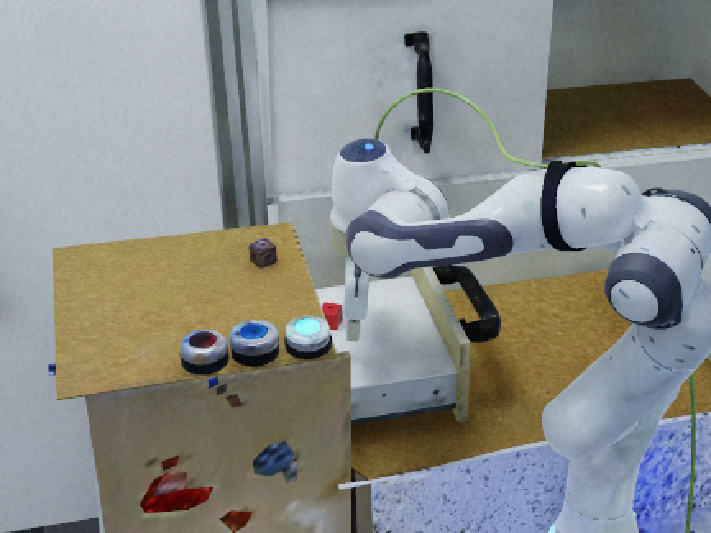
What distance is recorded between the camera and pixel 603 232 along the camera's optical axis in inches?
65.61

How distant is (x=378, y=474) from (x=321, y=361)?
23.2cm

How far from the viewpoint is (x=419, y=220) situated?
1843 mm

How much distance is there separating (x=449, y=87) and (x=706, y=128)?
0.604 m

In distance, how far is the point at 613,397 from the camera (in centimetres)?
182.9

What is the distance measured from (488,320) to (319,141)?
451 mm

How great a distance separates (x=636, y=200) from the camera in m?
1.668

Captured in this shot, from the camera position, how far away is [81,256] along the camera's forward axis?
2.175 m

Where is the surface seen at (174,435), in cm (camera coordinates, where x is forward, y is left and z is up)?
(193.8, 26.7, -25.2)

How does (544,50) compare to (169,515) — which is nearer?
(169,515)

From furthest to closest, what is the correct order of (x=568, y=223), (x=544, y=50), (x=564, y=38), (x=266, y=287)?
(x=564, y=38), (x=544, y=50), (x=266, y=287), (x=568, y=223)

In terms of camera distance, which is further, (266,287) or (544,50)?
(544,50)

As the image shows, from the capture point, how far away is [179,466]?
197.0 cm

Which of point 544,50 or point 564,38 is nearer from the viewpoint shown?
point 544,50

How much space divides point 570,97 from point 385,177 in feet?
2.990

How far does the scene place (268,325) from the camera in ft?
6.336

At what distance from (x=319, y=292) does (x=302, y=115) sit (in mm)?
309

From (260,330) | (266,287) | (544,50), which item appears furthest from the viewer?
(544,50)

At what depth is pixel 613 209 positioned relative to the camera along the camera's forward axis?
1.649 m

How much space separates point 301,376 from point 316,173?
1.607ft

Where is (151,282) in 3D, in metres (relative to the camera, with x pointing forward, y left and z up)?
(2.105, 0.325, -0.027)

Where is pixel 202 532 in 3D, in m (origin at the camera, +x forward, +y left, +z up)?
(2.047, 0.240, -0.420)

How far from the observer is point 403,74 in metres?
2.230
